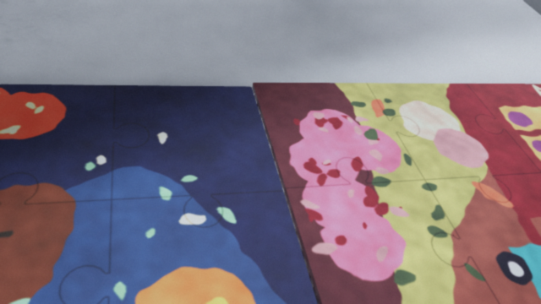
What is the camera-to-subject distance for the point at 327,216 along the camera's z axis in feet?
0.530

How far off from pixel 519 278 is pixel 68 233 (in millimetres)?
144

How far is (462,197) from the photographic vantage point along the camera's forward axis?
0.180m

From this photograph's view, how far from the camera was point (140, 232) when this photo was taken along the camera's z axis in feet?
0.473

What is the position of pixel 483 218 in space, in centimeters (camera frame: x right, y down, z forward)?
(7.8, 2.4, 17.4)

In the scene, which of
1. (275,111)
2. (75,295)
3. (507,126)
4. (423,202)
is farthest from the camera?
(507,126)

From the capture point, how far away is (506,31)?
1.003 feet

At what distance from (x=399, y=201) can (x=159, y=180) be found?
0.086 metres

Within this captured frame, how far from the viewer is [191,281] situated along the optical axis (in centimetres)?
13.5

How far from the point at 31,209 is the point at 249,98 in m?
0.096

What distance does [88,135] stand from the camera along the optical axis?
170 millimetres

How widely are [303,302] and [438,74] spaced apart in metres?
0.163

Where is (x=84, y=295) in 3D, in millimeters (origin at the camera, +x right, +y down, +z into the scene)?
(-50, 38, 127)

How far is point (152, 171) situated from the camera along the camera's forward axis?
6.42 inches

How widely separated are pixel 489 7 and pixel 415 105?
0.161 m

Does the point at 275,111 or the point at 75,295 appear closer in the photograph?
the point at 75,295

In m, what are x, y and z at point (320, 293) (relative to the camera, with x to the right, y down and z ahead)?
(0.015, 0.042, 0.139)

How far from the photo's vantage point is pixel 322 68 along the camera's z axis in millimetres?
235

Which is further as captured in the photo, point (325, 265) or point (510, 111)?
point (510, 111)

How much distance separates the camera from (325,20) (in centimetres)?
27.4

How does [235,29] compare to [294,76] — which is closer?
[294,76]

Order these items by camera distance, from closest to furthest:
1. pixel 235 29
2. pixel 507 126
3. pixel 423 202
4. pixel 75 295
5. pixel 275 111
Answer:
pixel 75 295
pixel 423 202
pixel 275 111
pixel 507 126
pixel 235 29

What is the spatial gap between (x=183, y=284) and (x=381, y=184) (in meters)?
0.083
